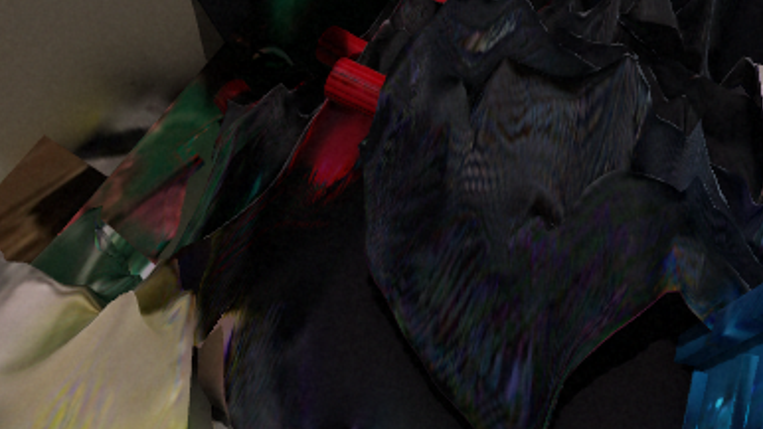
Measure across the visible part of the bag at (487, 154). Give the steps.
Real size: about 26.4 cm
Edges: (397, 54), (634, 318)
Size in pixels = sqrt((634 - 397)^2 + (318 - 54)^2) = 355 px
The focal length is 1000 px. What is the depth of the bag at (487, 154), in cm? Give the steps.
Distance = focal length * real size / size in pixels = 1000 * 26.4 / 355 = 74.4 cm
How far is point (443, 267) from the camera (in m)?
0.76
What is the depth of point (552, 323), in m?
0.74
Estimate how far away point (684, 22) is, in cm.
88.8
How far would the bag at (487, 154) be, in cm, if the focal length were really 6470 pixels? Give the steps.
Distance = focal length * real size / size in pixels = 6470 * 26.4 / 355 = 481.1 cm
